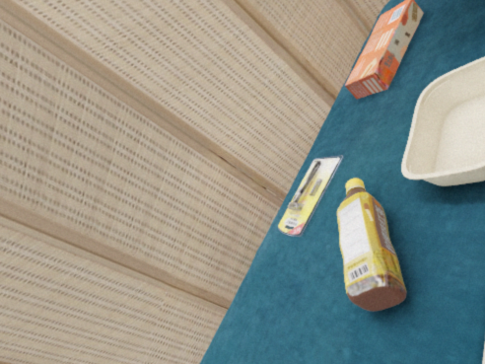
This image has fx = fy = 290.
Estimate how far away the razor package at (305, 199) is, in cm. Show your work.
Actual size ≈ 19.7 cm
Edge pixels: (287, 234), (329, 156)
Apparent size = √((329 − 287)² + (234 − 156)²) = 89 px
Distance from the camera = focal length × actual size ÷ apparent size = 290 × 19.7 ÷ 89 = 64.2 cm
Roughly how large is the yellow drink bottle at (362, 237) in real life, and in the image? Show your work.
Actual size ≈ 17.3 cm
Edge pixels: (350, 191), (381, 310)
Apparent size = √((381 − 350)² + (310 − 191)²) = 123 px
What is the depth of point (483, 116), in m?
0.405
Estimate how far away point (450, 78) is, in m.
0.429
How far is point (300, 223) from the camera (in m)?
0.605
